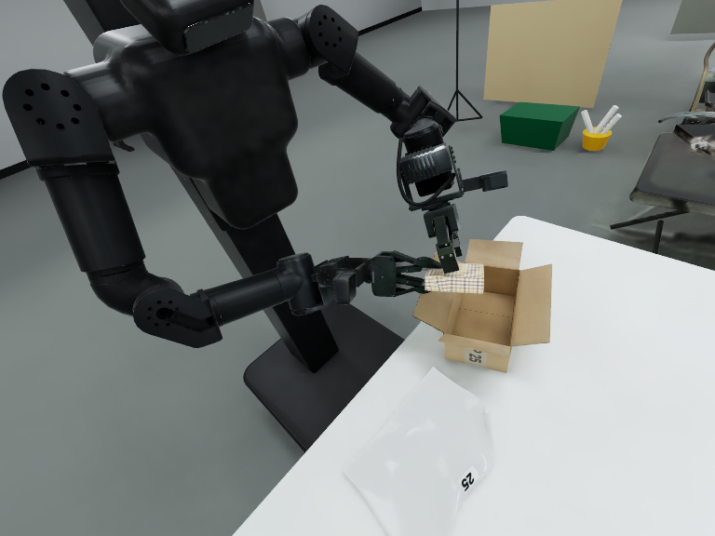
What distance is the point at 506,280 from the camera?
78.9 centimetres

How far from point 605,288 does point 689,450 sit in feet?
1.23

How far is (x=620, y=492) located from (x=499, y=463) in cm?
18.8

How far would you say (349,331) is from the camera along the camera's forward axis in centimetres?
154.1

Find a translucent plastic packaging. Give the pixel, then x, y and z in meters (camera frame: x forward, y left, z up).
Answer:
(451, 459), at (0.586, -0.173, -0.345)

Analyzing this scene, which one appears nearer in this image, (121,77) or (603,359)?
(121,77)

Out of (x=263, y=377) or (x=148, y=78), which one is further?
(x=263, y=377)

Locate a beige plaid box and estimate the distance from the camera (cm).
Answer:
(459, 283), 56.7 cm

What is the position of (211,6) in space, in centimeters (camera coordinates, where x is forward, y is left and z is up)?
(46.2, 18.7, 34.4)

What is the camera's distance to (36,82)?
1.476ft

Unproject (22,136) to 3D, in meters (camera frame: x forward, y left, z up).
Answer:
(0.455, 0.405, 0.161)

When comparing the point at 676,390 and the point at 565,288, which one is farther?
the point at 565,288

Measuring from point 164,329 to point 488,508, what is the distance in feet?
1.98

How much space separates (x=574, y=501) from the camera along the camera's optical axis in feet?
1.67

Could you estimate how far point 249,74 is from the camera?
59.1 cm

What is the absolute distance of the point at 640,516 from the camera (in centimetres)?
47.4

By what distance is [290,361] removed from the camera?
1499 mm

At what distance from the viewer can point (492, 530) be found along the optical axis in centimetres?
51.2

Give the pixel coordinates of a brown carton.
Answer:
(478,326)

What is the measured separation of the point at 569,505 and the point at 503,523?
11.1 centimetres
